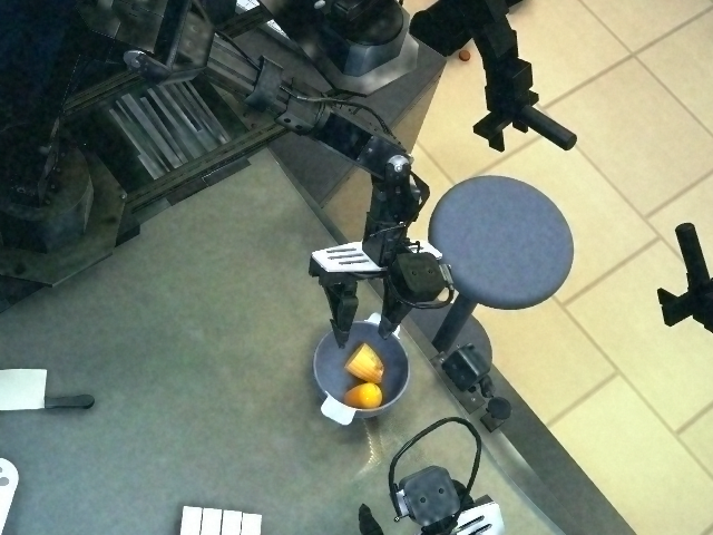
Question: The surface at (x=412, y=524) vs the surface at (x=438, y=223): is the first one nearer the camera?
A. No B. Yes
Answer: B.

Question: Of the cleaver at (x=18, y=395) and the surface at (x=139, y=93), is the latter farther from the camera?
A. Yes B. No
Answer: A.

Question: Range to the surface at (x=523, y=114)?
A. 1.51 metres B. 0.96 metres
Answer: A.

Question: Which of the surface at (x=74, y=451) and the surface at (x=528, y=380) is the camera farther from?
A. the surface at (x=74, y=451) B. the surface at (x=528, y=380)
Answer: B.

Question: Checking: how far is the surface at (x=637, y=255) from my camera right now?
A. 2.57 metres B. 10.61 metres C. 6.62 metres D. 4.12 metres
Answer: A.

Question: Next, the distance between the surface at (x=523, y=114) and the cleaver at (x=18, y=395).
A. 0.71 metres B. 0.40 metres
Answer: A.

